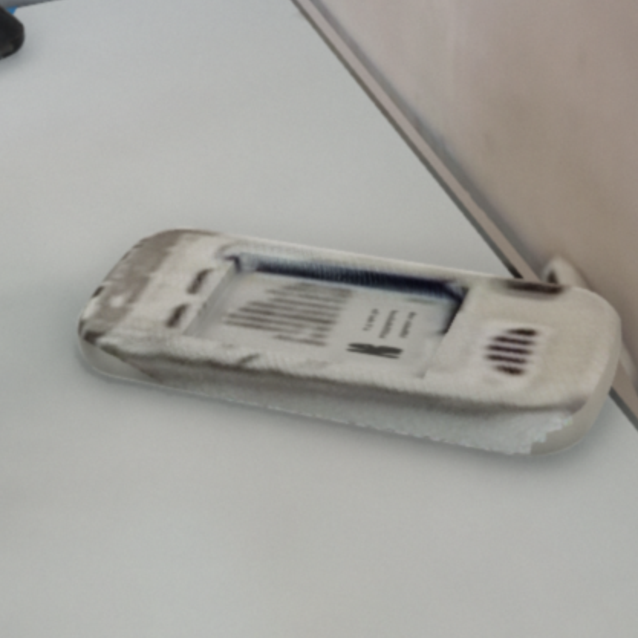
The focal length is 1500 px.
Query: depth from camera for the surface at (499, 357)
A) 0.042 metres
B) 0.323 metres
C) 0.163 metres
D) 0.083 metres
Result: B
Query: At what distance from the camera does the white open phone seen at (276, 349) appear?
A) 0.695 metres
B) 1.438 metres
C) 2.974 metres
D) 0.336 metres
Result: D
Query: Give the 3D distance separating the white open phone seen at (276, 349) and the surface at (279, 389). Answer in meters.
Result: 0.015 metres
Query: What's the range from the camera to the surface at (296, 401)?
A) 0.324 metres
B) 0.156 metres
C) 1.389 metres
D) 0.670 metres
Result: A
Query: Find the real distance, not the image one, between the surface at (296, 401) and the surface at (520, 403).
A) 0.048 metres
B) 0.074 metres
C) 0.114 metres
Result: A
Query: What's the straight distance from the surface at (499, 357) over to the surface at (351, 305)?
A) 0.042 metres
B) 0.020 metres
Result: A
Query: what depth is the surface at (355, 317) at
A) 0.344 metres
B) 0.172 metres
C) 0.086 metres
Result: A
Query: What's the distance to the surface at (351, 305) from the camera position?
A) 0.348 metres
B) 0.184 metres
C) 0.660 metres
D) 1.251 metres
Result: A
